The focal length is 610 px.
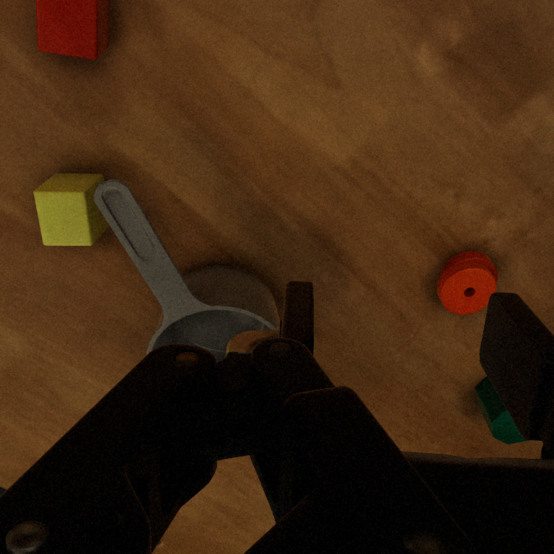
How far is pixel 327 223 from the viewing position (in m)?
0.385

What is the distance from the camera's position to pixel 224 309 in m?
0.343

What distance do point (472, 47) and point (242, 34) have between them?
0.411ft

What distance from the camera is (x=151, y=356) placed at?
11.7 centimetres

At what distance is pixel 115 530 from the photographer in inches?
3.12

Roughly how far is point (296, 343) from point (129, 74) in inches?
10.03

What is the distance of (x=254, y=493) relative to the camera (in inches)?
20.39

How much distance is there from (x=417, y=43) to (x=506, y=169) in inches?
3.85

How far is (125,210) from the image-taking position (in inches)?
12.33

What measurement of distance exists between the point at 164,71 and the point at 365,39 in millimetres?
110

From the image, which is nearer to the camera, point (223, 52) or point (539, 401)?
point (539, 401)

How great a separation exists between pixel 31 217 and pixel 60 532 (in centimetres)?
32.8

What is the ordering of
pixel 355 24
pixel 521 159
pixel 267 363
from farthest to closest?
pixel 521 159
pixel 355 24
pixel 267 363

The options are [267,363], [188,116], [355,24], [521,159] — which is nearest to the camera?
[267,363]

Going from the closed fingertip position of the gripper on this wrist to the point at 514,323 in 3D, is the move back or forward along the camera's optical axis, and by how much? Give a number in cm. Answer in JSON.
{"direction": "back", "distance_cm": 2.5}

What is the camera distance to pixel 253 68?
332 millimetres

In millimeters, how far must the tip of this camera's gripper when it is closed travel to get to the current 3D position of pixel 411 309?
261

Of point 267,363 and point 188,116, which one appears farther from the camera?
point 188,116

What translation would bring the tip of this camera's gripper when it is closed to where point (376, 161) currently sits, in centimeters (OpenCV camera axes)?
(2.7, -8.0, 19.4)

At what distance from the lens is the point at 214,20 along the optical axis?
0.318m

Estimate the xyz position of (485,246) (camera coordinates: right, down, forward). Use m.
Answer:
(0.137, -0.020, 0.400)

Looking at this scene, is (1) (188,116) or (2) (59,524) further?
(1) (188,116)

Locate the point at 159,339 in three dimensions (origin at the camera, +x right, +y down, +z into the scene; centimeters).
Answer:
(-7.5, 4.0, 38.5)

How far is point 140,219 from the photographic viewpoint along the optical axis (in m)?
0.314

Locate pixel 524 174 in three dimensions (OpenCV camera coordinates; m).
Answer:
(0.152, -0.063, 0.374)

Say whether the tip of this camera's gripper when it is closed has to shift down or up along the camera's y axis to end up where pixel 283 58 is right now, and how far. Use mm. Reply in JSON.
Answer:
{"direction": "up", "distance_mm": 129}
